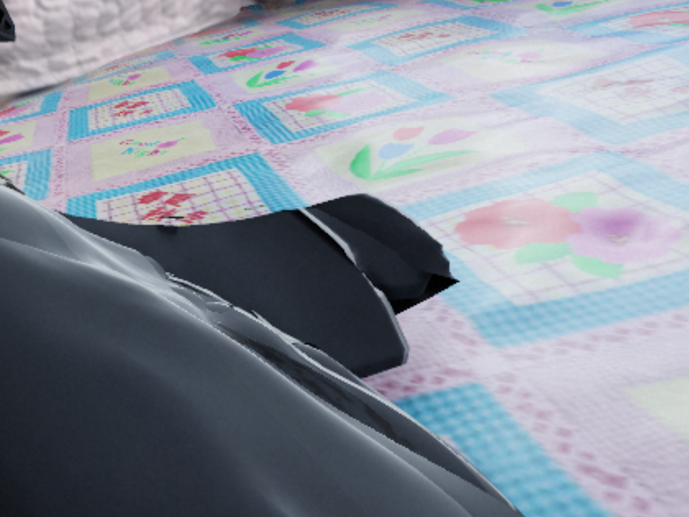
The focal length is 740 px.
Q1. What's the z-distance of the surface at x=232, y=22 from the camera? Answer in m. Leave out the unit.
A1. 1.877

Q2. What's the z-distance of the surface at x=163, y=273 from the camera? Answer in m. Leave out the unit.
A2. 0.298

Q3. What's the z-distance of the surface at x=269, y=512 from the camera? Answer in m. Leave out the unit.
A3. 0.121

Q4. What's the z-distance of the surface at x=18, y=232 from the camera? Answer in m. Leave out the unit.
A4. 0.175

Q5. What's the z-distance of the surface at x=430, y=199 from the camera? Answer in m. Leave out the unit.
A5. 0.610

